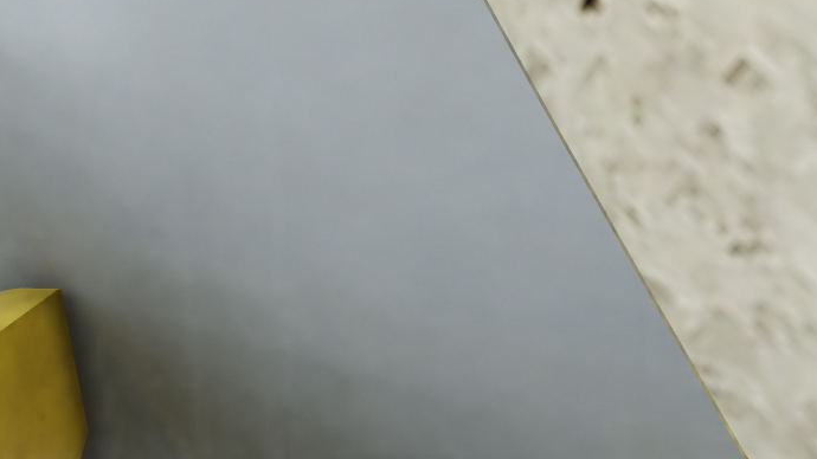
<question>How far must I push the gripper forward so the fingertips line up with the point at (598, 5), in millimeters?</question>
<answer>52 mm.</answer>
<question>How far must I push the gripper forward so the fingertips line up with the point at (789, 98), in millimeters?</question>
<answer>35 mm.</answer>
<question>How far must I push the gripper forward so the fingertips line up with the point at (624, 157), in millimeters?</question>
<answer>45 mm.</answer>
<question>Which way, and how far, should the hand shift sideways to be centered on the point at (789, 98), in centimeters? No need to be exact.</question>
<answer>Right 4 cm.</answer>
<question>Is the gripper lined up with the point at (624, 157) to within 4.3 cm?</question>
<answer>Yes.</answer>
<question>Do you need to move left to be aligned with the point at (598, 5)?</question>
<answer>No.</answer>
